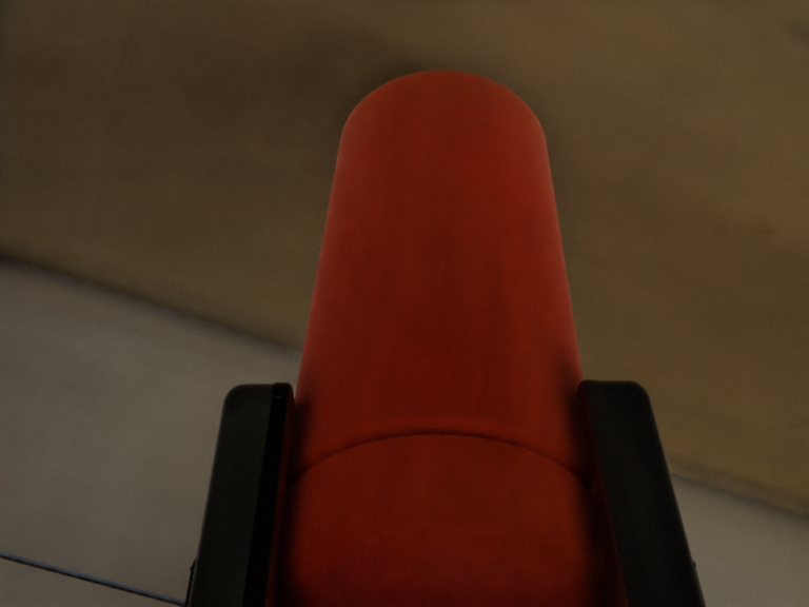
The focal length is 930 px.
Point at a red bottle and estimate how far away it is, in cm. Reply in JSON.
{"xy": [452, 316], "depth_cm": 9.9}
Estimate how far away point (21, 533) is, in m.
0.160
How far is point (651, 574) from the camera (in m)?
0.080
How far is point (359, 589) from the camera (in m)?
0.079
